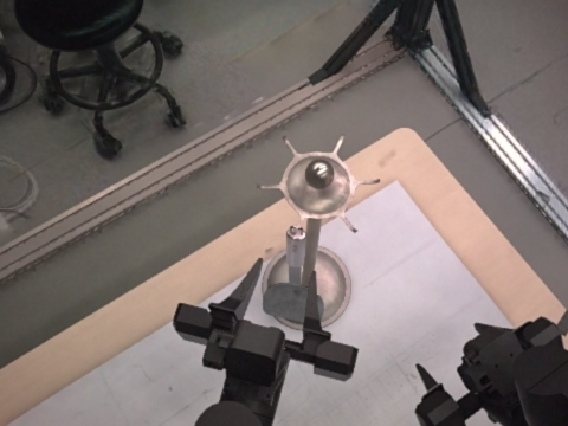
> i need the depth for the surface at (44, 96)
Judging by eye, the surface at (44, 96) is 1.91 m from the camera.
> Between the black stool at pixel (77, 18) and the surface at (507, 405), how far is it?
The surface at (507, 405) and the black stool at pixel (77, 18) are 1.35 m apart.
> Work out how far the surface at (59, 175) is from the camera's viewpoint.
From the viewpoint of this photo, the surface at (59, 175) is 1.86 m away.
